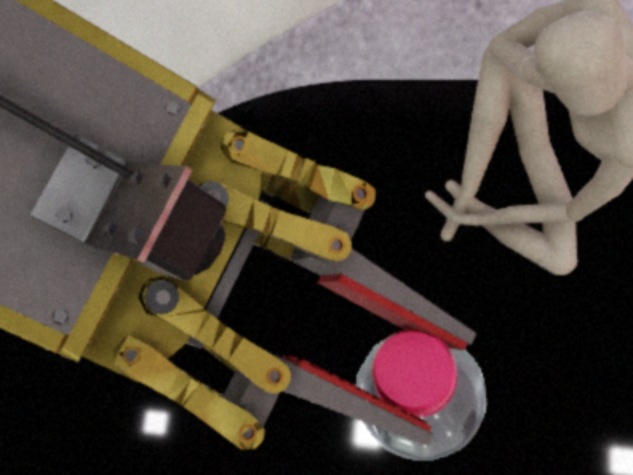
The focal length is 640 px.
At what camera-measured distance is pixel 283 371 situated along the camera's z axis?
20.5cm

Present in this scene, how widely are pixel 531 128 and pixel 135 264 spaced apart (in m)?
0.381

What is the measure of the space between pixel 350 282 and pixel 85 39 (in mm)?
114

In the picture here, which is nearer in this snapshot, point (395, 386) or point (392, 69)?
point (395, 386)

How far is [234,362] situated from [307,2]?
39.15 inches

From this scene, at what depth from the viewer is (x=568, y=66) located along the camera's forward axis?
318mm

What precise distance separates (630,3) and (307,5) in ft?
1.599

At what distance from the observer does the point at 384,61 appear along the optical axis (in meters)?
1.028

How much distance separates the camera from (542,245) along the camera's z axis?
486 millimetres

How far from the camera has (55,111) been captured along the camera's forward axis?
0.607 ft

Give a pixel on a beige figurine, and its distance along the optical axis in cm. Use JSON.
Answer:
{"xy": [581, 31], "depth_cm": 31.4}

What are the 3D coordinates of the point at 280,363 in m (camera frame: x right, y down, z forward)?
(-0.012, 0.041, 0.205)

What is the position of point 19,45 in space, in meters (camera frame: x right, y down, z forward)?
(-0.085, -0.055, 0.183)

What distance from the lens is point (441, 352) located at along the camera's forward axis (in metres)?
0.229

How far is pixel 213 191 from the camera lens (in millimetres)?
199

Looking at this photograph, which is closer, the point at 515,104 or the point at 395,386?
the point at 395,386

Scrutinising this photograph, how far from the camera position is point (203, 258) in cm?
17.6
